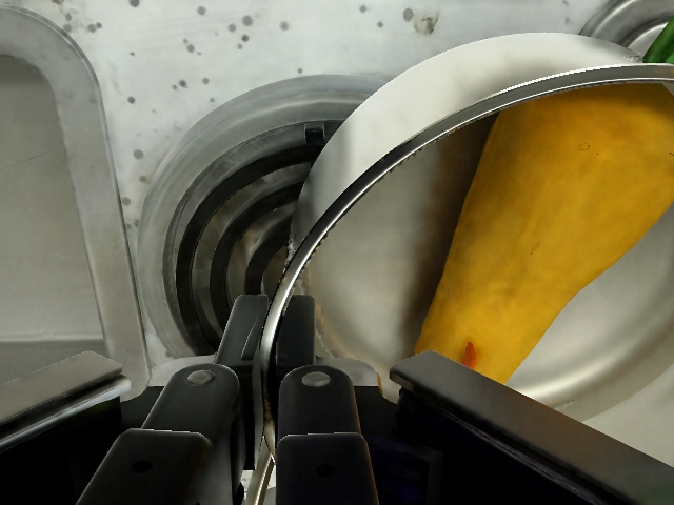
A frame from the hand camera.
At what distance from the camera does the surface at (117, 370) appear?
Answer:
4.2 inches.
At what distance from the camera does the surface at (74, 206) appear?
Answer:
12.0 inches.
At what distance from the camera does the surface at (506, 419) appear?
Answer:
3.7 inches.
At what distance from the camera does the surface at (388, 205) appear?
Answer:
7.3 inches.
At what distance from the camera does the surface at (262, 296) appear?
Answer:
6.0 inches.
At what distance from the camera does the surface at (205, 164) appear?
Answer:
8.5 inches.
